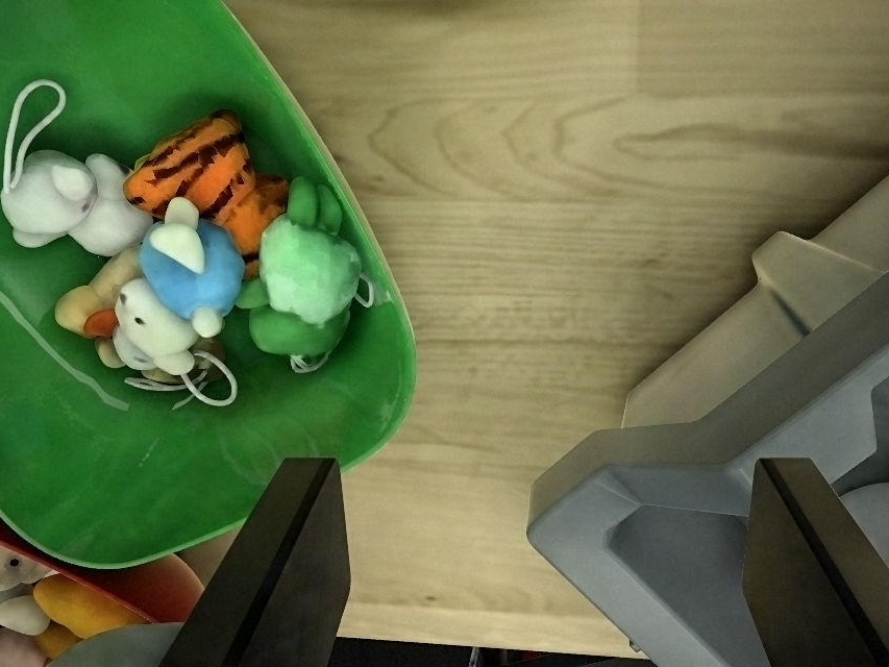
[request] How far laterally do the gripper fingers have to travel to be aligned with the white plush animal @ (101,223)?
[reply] left: 7.2 inches
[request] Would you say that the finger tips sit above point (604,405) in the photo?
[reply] no
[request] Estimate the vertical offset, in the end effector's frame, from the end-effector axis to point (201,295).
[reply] down: 0.9 inches
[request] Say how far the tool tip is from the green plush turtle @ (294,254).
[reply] about 8.4 inches
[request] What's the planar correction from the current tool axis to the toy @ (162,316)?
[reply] left: 5.8 inches / down: 1.4 inches
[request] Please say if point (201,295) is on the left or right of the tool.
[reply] left
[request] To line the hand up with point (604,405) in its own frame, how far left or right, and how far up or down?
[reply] right: 1.3 inches / down: 3.5 inches
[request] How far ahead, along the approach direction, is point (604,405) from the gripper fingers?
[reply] about 8.7 inches
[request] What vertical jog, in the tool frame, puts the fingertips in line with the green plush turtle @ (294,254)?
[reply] down: 0.4 inches
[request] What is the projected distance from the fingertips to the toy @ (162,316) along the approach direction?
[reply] about 7.4 inches
